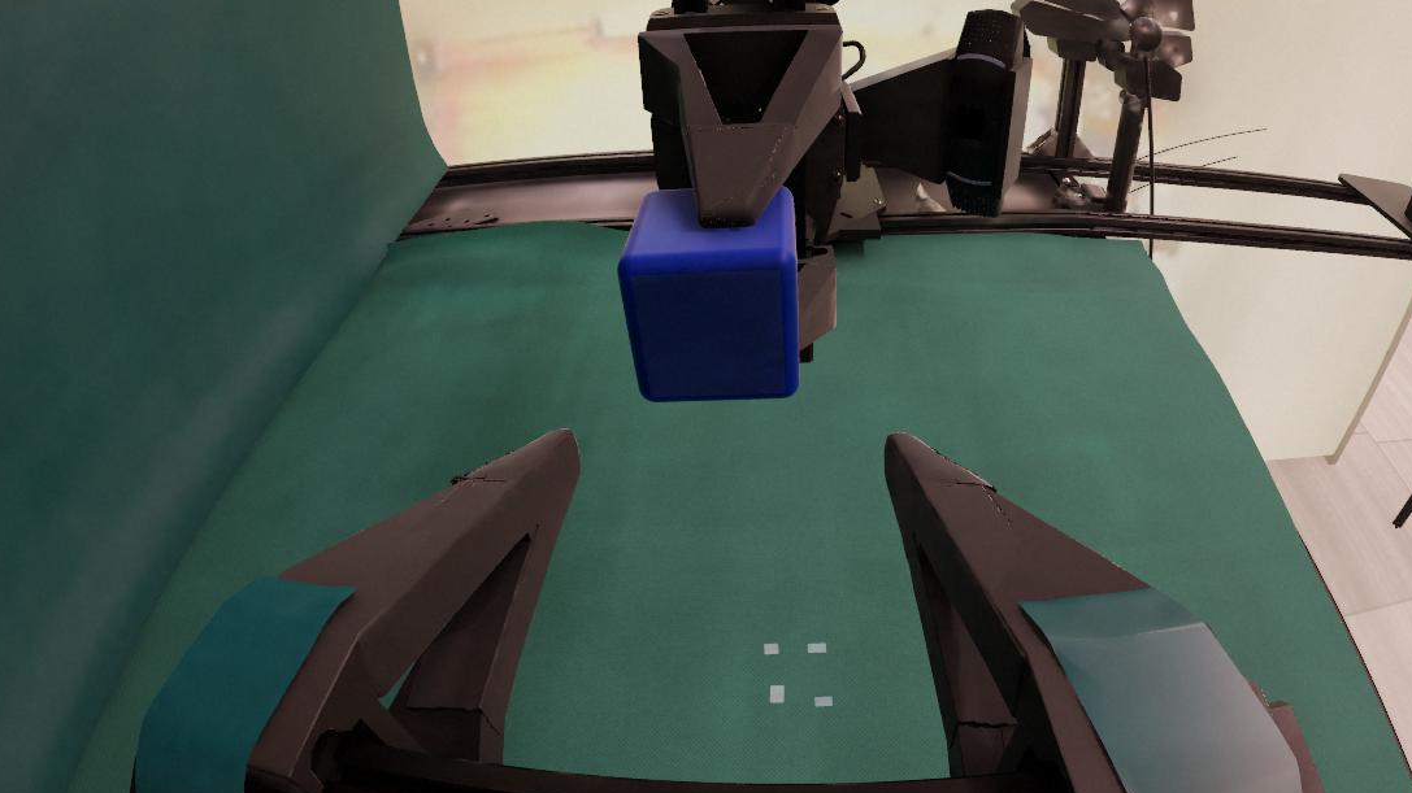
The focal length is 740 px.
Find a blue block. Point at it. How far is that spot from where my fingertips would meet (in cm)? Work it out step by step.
Where the fingertips would meet: pixel (727, 454), depth: about 14.4 cm
Blue block: pixel (680, 309), depth: about 15.9 cm
Ahead = object depth - fingertip depth = 15.9 - 14.4 = 1.5 cm
Right of the fingertips: about -1.2 cm
Down from the fingertips: about -3.0 cm
Distance = sqrt(ahead^2 + right^2 + down^2) = sqrt(1.5^2 + (-1.2)^2 + (-3.0)^2) = 3.6 cm
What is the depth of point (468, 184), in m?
0.77
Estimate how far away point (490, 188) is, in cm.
75.5
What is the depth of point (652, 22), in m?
0.20
